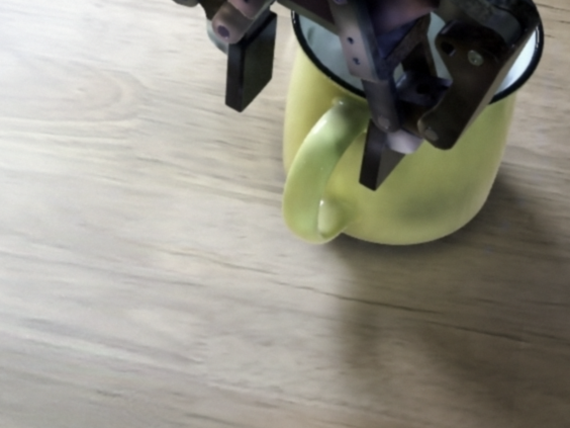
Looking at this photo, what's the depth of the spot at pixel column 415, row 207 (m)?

0.872 meters

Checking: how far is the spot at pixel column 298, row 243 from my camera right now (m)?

0.892 meters

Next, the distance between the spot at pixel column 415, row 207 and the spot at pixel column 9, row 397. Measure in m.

0.172 meters

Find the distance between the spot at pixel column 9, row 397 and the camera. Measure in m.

0.827 meters

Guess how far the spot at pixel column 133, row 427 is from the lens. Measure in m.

0.825 meters

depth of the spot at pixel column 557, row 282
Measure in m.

0.894 meters

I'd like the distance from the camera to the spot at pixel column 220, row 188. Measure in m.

0.907 meters

